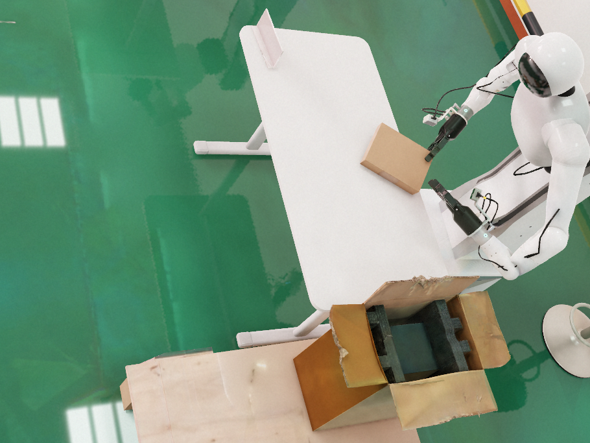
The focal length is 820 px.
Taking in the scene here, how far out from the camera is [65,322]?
3.018 meters

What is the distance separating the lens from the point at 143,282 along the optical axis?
10.576ft

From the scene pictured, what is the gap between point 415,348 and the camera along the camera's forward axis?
9.315 feet

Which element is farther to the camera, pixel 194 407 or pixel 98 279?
pixel 98 279

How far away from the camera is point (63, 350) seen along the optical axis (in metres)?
2.966

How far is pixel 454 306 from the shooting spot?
2.881 meters

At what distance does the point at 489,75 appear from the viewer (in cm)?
317.0

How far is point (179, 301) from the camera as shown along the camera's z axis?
325.0 cm

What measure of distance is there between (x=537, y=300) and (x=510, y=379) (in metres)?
0.509

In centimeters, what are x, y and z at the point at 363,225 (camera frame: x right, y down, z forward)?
(24.5, 1.4, 292.0)

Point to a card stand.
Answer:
(268, 35)

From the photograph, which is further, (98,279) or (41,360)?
(98,279)

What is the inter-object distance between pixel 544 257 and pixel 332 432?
101.2 cm

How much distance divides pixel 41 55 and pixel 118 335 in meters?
1.294

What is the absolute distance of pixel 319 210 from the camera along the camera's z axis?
2867 millimetres

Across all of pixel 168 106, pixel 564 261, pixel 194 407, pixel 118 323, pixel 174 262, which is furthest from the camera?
pixel 564 261

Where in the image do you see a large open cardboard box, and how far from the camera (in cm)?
(339, 375), 282.8 cm

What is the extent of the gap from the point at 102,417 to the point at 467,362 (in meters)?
1.297

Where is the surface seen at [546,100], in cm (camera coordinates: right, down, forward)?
(83.0, -39.8, 265.9)

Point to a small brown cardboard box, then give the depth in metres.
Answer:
(406, 160), 3.061 metres
